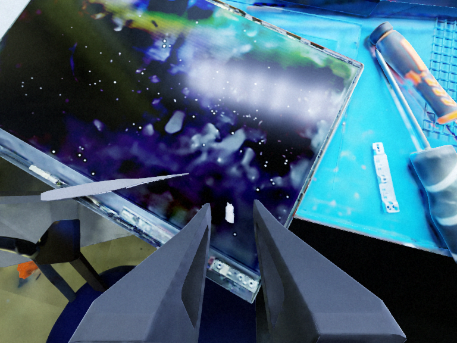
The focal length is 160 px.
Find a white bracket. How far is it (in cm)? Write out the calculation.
Position in the image: (385, 184)
Edges: (377, 142), (391, 212)
Span in the image = √((391 − 377)² + (212 − 142)²) = 71 px
Real span ≈ 5.8 cm
Depth = focal length × real span ÷ span in the image = 160 × 5.8 ÷ 71 = 13.1 cm
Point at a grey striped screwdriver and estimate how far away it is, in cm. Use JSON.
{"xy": [441, 202], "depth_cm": 11.5}
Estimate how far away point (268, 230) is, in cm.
7.1
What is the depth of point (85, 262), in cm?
37.7
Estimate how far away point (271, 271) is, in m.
0.09
